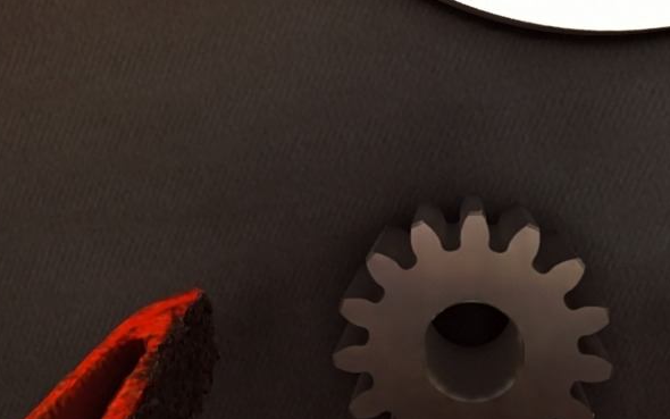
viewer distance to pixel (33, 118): 14.5 centimeters
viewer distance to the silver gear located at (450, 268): 11.0 centimeters
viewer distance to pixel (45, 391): 15.3 centimeters
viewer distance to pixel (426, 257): 11.1 centimeters
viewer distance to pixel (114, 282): 14.7 centimeters
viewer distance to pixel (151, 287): 14.6 centimeters
